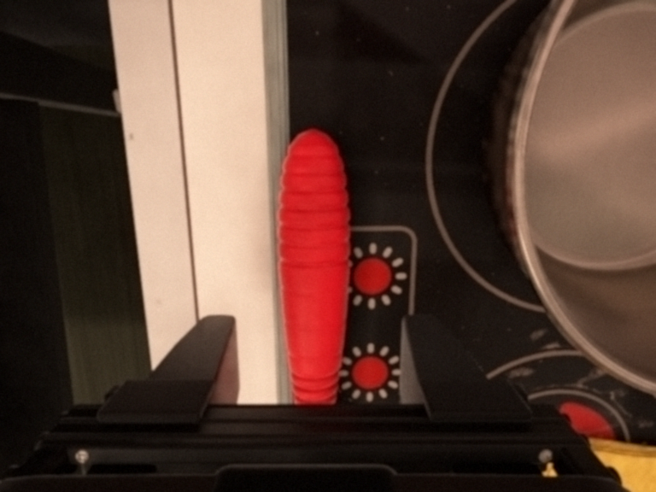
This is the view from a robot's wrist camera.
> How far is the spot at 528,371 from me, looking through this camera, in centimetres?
Somewhere near 15.0 centimetres.
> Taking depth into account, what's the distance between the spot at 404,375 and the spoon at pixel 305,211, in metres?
Roughly 0.053 metres.
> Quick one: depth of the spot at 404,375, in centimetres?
I'd estimate 11.2 centimetres.
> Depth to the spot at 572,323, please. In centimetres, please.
The spot at 572,323 sits about 8.8 centimetres away.
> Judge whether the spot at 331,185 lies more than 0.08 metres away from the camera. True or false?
true
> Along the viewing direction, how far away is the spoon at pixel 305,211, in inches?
4.6 inches from the camera.
